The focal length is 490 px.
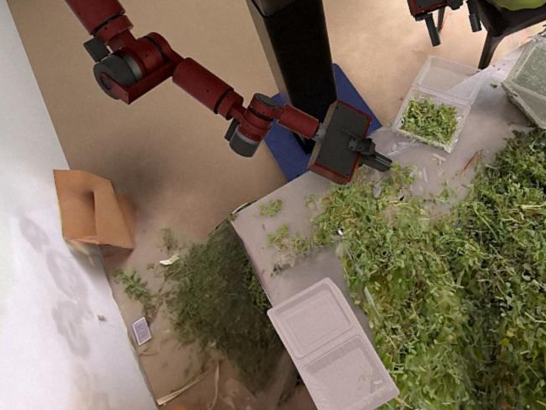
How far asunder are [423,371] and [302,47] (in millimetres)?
898

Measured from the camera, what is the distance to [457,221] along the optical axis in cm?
96.1

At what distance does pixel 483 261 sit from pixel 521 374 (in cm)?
20.0

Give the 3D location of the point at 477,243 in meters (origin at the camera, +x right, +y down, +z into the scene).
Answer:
(0.384, 0.073, 0.913)

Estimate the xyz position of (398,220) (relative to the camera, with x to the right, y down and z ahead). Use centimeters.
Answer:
(25.6, 3.1, 98.8)

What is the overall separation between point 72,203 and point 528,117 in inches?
61.29

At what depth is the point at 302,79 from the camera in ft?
4.854

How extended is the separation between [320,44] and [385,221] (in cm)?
63.3

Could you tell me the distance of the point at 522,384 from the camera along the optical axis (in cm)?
80.0

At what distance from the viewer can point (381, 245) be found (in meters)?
0.961

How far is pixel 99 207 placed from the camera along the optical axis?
1904 millimetres

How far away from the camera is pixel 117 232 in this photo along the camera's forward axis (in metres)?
1.913

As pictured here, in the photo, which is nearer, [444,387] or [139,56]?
[444,387]

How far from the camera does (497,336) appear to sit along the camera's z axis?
83.0 centimetres

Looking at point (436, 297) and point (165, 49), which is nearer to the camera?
point (436, 297)

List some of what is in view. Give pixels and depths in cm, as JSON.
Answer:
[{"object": "brown cardboard box", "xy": [79, 188], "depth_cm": 190.4}]

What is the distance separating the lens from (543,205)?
33.83 inches
